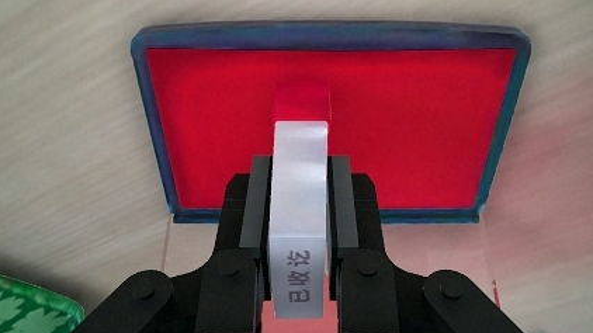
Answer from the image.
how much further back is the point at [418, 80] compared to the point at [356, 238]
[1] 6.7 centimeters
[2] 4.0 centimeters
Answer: 2
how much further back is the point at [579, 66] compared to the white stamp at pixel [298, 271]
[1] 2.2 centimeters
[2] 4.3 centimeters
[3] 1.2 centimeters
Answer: 2
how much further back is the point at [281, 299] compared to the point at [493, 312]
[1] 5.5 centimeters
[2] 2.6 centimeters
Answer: 2
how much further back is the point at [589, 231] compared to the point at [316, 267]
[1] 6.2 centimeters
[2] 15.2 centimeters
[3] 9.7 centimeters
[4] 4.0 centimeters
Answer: 3
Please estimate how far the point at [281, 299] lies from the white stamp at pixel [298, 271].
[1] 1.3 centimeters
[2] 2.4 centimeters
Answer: 1
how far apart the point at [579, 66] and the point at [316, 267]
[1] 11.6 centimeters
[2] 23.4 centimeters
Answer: 1
